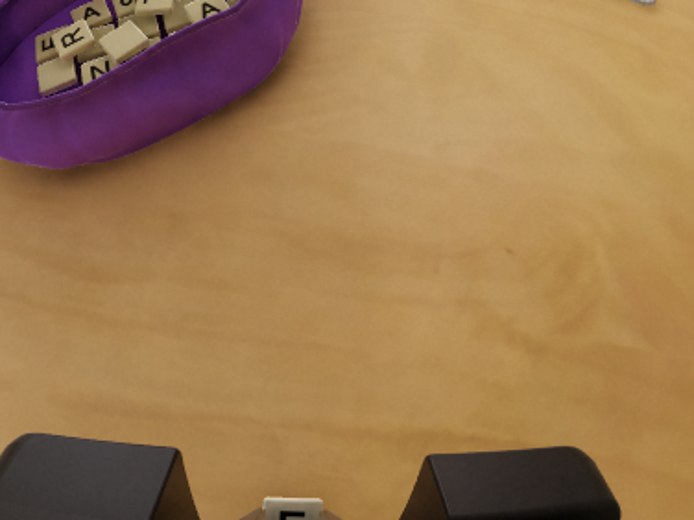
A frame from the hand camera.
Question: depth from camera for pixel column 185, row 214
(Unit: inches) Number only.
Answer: 8.5

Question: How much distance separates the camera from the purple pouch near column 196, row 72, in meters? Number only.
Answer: 0.211

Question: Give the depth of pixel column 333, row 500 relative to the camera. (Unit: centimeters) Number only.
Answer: 18.8

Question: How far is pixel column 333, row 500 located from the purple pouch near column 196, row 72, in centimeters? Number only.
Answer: 18.8

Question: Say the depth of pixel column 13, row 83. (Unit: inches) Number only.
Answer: 8.1

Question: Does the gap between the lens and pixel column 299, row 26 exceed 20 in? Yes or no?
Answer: No

